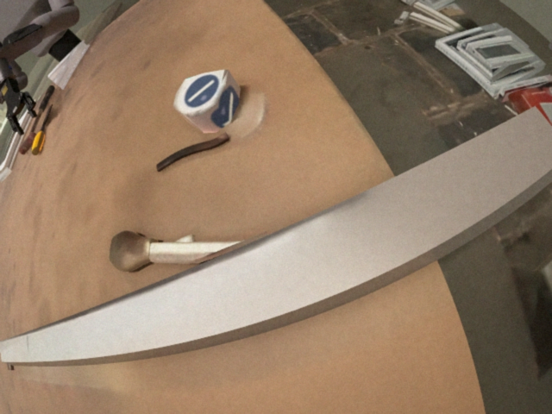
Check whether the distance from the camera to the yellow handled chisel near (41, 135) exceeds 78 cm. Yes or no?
no
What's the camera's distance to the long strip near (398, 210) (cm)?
12.9
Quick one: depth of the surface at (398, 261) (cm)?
11.9
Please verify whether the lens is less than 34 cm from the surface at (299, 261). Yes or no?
yes
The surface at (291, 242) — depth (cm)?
14.3
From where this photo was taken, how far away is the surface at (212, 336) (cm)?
13.9
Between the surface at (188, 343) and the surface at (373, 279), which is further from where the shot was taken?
surface at (188, 343)
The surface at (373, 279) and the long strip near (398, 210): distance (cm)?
3.9
